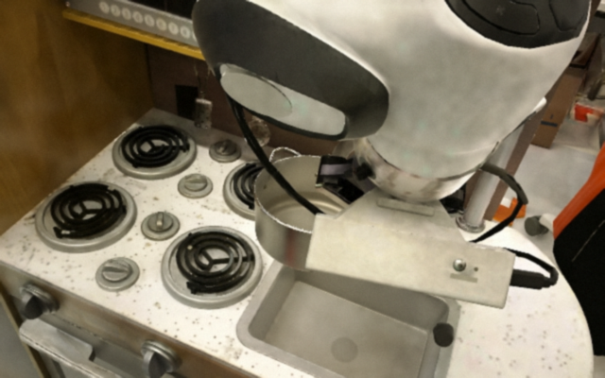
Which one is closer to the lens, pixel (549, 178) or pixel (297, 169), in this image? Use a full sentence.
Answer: Of pixel (549, 178) and pixel (297, 169), the camera is closer to pixel (297, 169).
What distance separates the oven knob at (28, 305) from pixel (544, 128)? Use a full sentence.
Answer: Between the oven knob at (28, 305) and pixel (544, 128), the distance is 1.773 m.
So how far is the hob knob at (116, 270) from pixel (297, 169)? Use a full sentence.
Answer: The distance from the hob knob at (116, 270) to pixel (297, 169) is 0.278 m.
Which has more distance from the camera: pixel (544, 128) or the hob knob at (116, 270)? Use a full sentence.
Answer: Comparing the hob knob at (116, 270) with pixel (544, 128), the object at greater depth is pixel (544, 128).
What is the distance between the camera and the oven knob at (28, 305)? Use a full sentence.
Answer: Relative to the camera, the oven knob at (28, 305) sits at a depth of 0.677 m.
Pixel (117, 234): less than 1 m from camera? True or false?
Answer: True.
